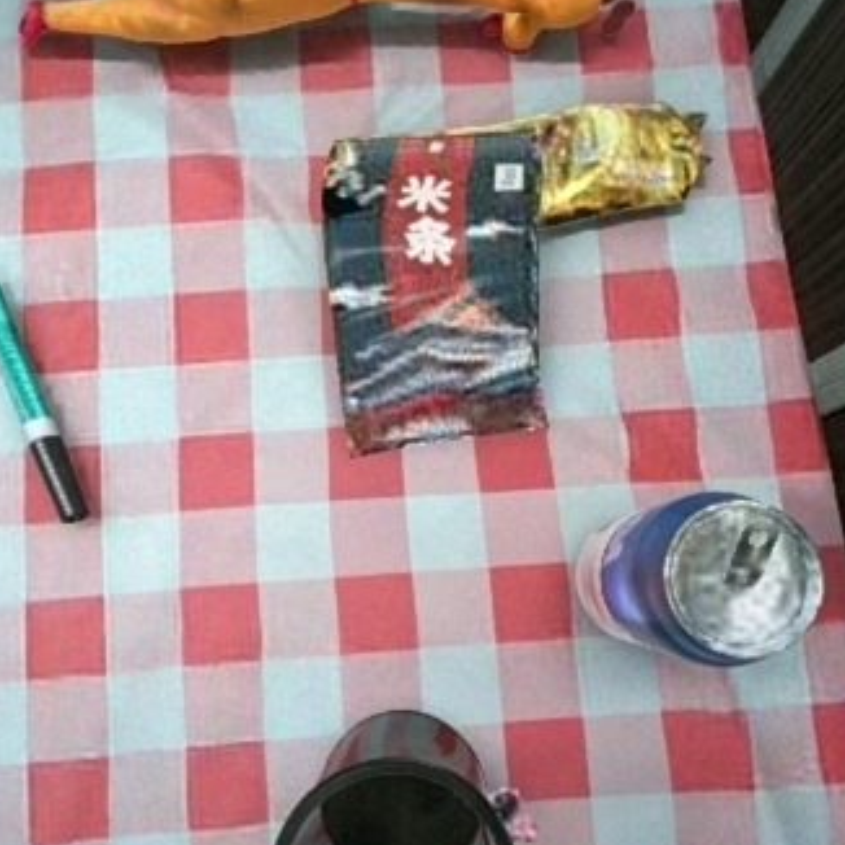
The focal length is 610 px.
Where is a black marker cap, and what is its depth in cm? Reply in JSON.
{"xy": [47, 462], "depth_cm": 31.3}
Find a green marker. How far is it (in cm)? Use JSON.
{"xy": [19, 377], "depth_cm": 31.8}
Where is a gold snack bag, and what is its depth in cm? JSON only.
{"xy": [623, 146], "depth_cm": 32.3}
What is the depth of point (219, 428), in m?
0.33
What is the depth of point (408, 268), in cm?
30.5
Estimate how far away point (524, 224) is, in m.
0.31
